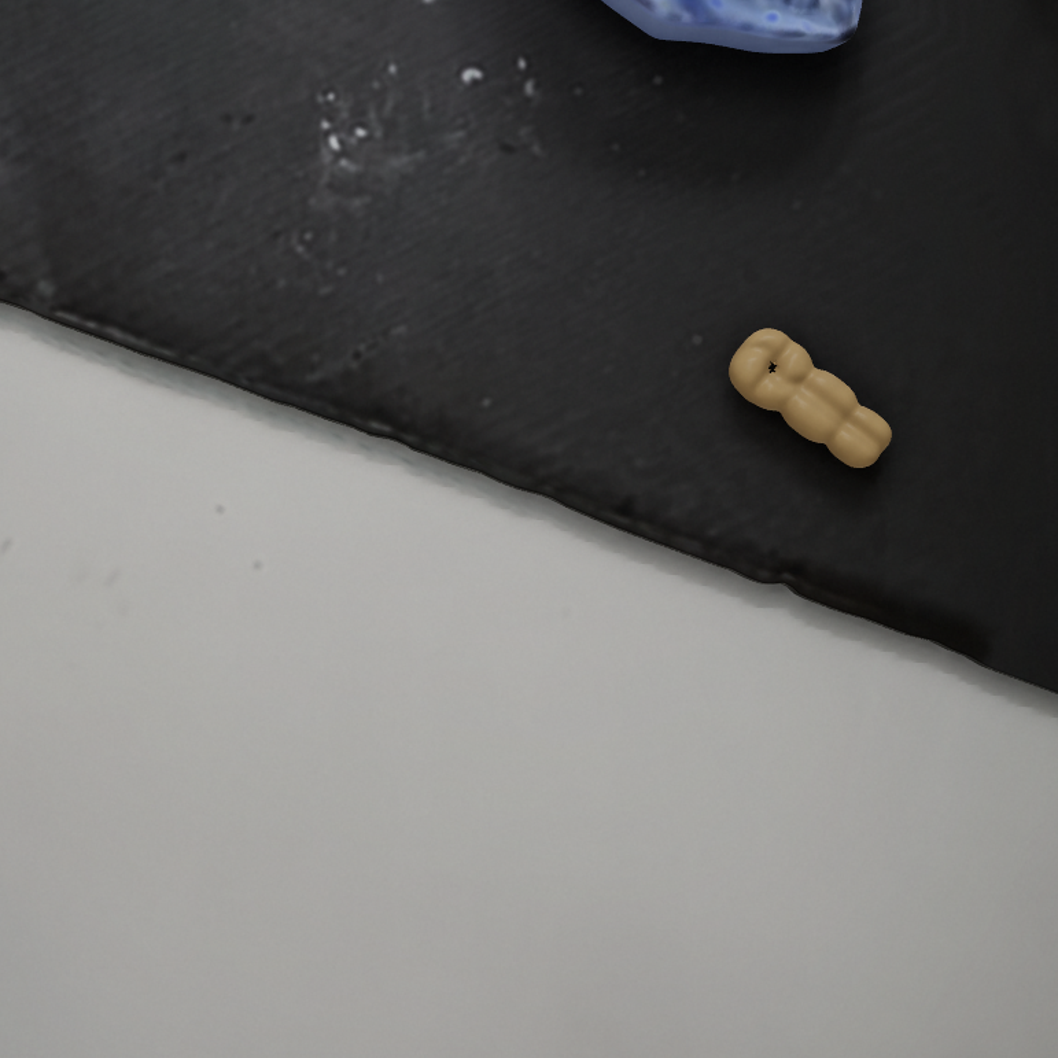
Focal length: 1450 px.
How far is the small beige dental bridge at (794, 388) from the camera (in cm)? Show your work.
Physical size ≈ 2.5 cm
Opposite edges: (739, 347), (880, 453)
Size in the image = √((880 − 739)² + (453 − 347)²) = 176 px
Depth = focal length × physical size / size in the image = 1450 × 2.5 / 176 = 20.6 cm
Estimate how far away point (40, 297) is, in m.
0.210
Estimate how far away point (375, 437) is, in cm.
21.5
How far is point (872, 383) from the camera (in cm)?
21.1
